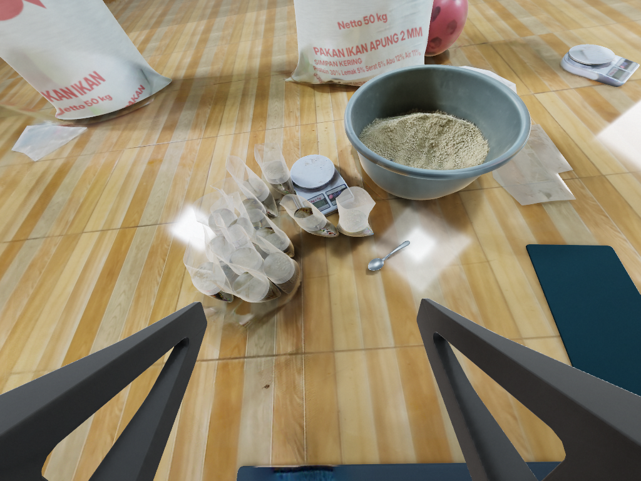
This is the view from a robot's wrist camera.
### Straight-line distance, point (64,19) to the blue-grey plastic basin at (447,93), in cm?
129.9 cm

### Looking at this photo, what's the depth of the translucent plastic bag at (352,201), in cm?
54.3 cm

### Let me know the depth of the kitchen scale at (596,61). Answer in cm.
79.9 cm

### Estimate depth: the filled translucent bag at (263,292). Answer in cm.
47.3 cm

